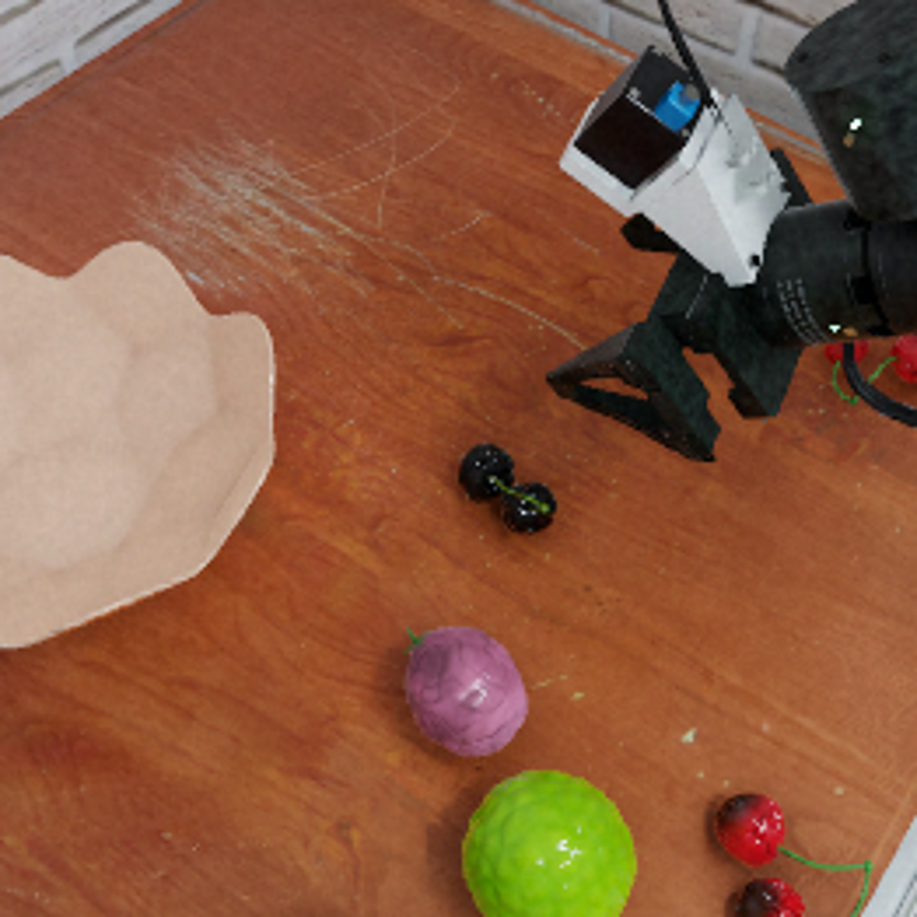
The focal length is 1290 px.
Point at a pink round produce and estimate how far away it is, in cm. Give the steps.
Position in the image: (460, 673)
Edge pixels: (465, 626), (465, 756)
Size in pixels = 756 - 626 = 130 px
Real size ≈ 5.7 cm
Depth = focal length · real size / size in pixels = 1290 · 5.7 / 130 = 56.6 cm
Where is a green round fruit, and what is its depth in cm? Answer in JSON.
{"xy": [565, 890], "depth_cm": 50.6}
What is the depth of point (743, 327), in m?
0.518
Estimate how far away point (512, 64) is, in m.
0.933
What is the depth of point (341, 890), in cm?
56.6
